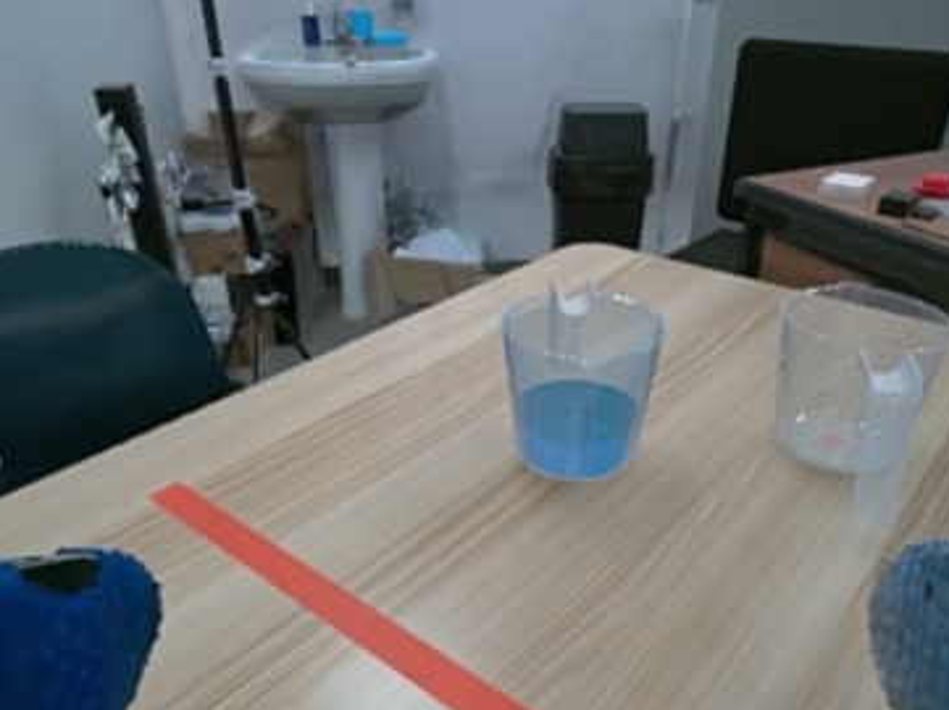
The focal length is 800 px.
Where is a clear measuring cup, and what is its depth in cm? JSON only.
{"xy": [881, 377], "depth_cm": 42.4}
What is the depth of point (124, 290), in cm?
62.1
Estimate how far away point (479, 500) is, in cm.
44.9
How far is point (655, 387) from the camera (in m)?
0.566
